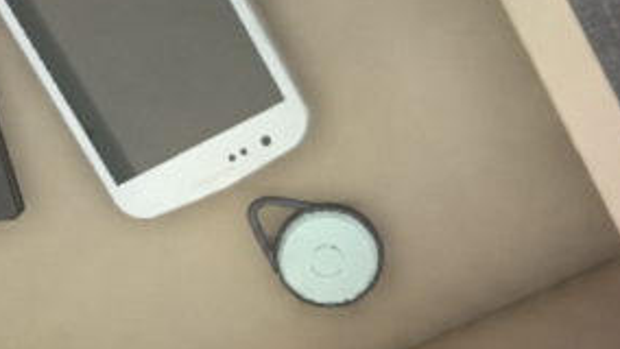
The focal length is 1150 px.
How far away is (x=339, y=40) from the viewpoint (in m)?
0.331

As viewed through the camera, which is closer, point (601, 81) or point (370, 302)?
point (601, 81)

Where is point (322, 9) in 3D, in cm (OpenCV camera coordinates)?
(0.3, -4.7, 32.9)

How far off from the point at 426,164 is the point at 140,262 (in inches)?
3.73

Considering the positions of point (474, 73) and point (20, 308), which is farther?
point (20, 308)

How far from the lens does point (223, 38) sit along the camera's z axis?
325mm

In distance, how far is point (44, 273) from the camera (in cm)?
36.4

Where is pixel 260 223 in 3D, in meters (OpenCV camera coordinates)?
(-0.015, 0.015, 0.351)

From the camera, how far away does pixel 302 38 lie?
332 millimetres

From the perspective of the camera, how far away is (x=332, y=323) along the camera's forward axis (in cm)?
35.9

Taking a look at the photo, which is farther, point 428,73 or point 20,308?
point 20,308

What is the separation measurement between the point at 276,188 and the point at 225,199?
16 millimetres

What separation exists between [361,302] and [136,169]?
0.081 metres

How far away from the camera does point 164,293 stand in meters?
0.362

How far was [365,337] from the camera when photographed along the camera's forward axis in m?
0.360

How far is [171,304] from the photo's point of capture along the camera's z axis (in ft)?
1.190

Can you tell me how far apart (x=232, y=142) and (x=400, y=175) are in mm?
51

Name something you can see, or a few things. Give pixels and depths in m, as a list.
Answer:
- small round tag (326, 269): 0.346 m
- white smartphone (175, 123): 0.334 m
